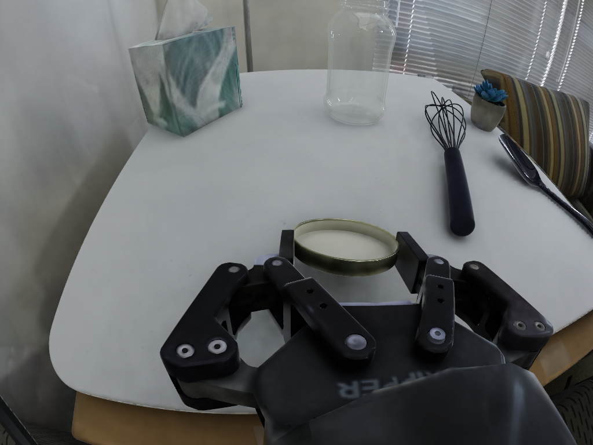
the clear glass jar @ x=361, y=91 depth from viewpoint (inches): 12
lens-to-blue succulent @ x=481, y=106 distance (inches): 13
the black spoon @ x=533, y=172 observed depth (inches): 11
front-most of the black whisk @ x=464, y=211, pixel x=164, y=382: pixel x=164, y=382
